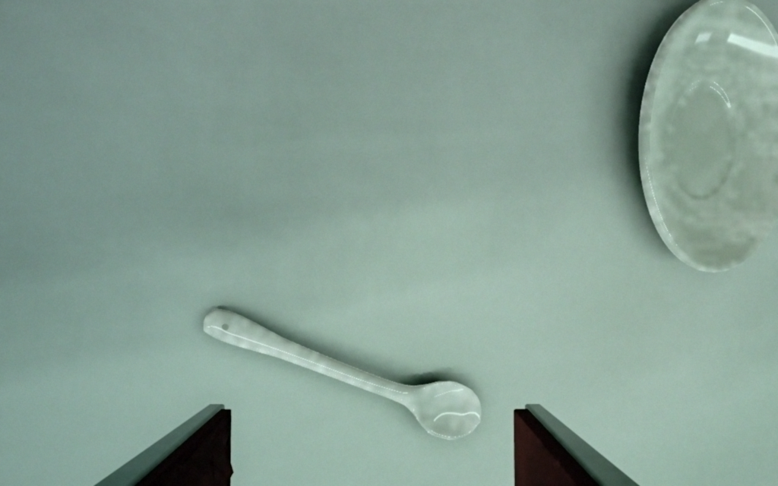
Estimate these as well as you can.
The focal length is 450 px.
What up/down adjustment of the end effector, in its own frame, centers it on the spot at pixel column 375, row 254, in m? 0.046 meters up
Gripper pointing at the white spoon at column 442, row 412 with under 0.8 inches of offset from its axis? No
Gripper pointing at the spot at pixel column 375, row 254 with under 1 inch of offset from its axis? No
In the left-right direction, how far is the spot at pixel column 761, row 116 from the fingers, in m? 0.233 meters to the right
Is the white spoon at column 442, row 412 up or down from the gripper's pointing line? Down
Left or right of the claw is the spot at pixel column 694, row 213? Right
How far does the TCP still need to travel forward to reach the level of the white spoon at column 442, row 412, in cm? Around 9.5 centimeters
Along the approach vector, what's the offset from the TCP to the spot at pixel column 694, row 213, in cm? Around 15.6 centimeters
